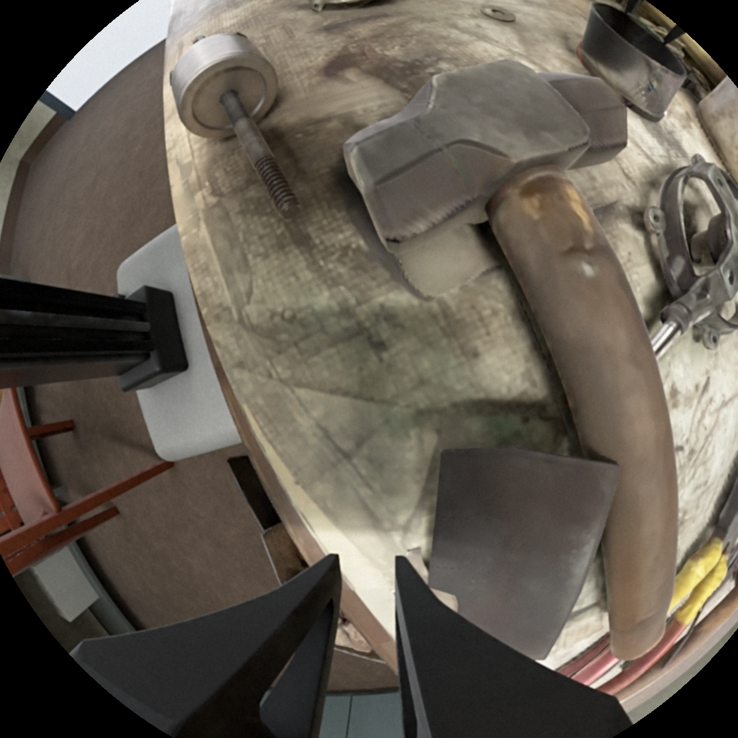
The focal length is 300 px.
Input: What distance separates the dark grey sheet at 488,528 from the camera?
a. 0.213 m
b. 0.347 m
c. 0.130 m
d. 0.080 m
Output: d
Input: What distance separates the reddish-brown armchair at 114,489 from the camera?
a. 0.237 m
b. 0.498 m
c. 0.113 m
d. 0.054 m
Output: b
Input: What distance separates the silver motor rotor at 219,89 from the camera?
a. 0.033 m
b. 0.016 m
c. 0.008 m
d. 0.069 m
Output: d
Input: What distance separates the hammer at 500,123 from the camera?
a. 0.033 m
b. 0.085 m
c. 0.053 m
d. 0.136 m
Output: c
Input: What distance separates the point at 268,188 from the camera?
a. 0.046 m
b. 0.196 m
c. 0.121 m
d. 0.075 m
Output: d
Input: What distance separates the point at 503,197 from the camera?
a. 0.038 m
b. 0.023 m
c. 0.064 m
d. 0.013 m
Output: c
